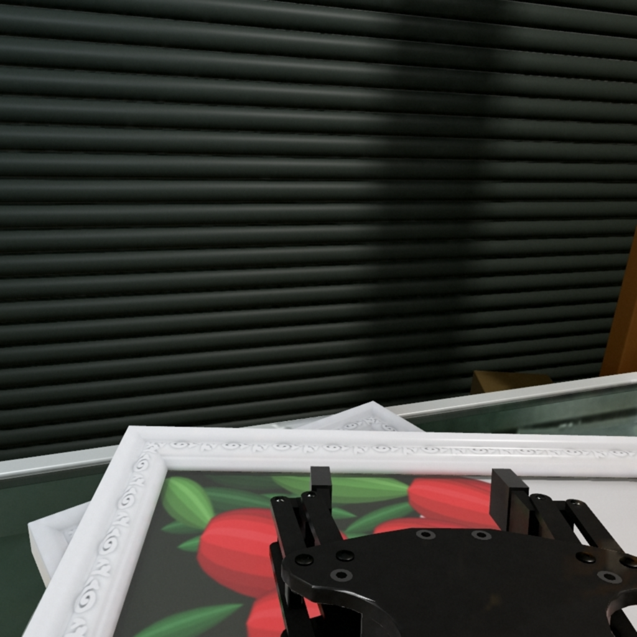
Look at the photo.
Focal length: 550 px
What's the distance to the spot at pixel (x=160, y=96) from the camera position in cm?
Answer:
169
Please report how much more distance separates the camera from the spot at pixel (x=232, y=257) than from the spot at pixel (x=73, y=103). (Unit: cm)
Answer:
30
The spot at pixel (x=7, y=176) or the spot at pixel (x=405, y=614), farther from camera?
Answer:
spot at pixel (x=7, y=176)
